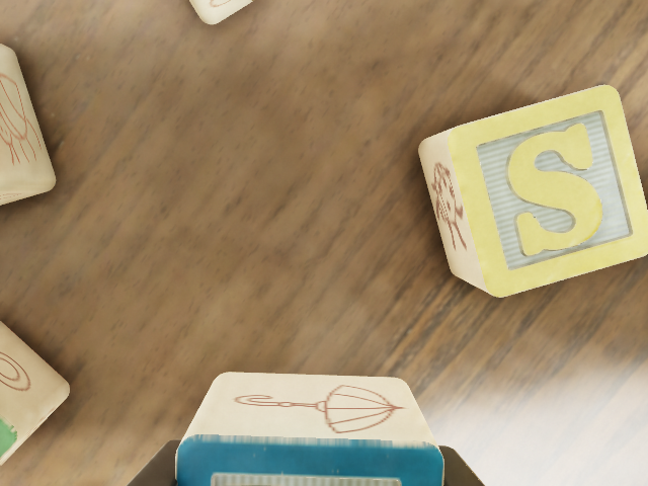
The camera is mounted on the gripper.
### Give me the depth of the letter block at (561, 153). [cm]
About 12.2 centimetres

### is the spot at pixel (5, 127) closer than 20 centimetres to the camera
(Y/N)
Y

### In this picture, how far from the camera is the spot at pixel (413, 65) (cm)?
About 15.0 centimetres

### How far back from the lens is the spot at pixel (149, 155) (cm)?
About 14.9 centimetres

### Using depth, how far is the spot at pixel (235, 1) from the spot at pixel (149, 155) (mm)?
About 35 millimetres

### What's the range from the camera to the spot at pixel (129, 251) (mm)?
About 151 millimetres

